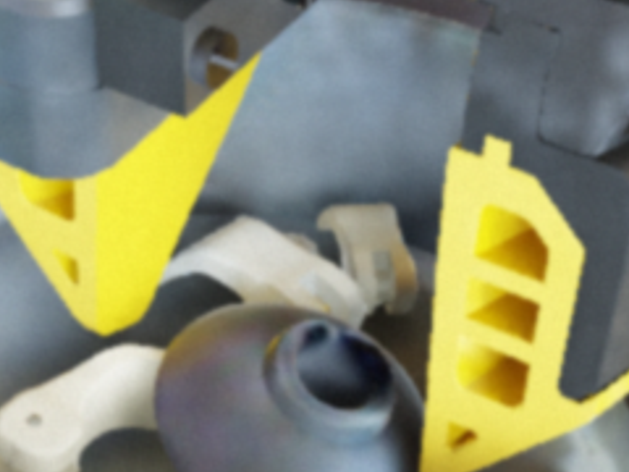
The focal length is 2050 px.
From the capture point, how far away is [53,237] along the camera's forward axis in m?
0.32

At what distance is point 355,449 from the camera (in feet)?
1.00

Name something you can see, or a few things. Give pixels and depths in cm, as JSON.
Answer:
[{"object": "cream plastic fitting", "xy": [365, 239], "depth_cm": 35.8}, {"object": "cream lever", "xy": [35, 426], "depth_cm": 30.5}, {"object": "dark rounded hollow cup", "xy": [268, 371], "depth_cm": 30.6}]

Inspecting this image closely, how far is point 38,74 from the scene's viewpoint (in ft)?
0.70

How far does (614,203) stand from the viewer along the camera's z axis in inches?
10.14

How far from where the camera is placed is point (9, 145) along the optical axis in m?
0.22

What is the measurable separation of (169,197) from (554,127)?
0.09m

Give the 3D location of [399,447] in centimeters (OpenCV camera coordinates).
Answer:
(1.3, 3.2, 31.2)

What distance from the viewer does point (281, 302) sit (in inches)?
12.92

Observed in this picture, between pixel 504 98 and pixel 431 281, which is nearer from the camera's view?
pixel 504 98

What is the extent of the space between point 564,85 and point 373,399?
7.4cm

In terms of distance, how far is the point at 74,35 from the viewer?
0.21m

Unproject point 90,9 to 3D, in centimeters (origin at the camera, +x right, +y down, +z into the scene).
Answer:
(-2.3, -2.3, 21.1)

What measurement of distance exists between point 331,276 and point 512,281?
0.07 m

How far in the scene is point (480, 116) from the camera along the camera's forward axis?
26.2cm

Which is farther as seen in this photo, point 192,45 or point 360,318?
point 360,318

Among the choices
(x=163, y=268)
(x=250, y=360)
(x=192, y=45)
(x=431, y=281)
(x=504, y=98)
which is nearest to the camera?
(x=192, y=45)
